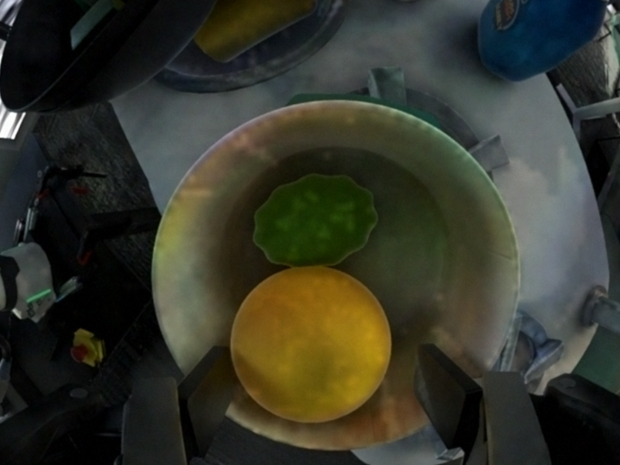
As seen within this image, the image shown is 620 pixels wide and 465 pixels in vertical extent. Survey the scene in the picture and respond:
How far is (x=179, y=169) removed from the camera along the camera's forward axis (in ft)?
0.525

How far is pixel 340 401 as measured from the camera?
0.263 feet

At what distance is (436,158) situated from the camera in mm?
84

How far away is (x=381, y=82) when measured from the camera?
0.128 meters

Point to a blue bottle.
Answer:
(523, 42)

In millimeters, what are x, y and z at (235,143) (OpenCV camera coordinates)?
(-22, -26, 79)

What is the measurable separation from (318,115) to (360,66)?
0.106 metres

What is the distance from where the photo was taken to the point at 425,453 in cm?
18.6

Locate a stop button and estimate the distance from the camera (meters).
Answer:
(87, 338), 0.472 meters

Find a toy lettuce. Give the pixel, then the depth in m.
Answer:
(328, 228), 0.100 m

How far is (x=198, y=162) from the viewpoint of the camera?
76 mm

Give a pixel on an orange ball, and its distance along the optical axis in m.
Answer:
[300, 320], 0.084 m

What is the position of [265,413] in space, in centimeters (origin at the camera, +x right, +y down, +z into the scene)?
(-1.9, 7.5, 9.9)

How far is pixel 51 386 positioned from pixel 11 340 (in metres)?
0.232

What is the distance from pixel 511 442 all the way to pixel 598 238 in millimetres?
272

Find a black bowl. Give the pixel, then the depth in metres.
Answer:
(162, 31), 0.091 metres

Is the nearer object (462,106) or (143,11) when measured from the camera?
(143,11)

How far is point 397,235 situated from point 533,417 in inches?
4.18

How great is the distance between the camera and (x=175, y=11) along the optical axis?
0.087 metres

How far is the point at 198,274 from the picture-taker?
11.2 centimetres

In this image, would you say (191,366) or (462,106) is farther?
(462,106)

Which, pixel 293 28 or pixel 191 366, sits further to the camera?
pixel 293 28
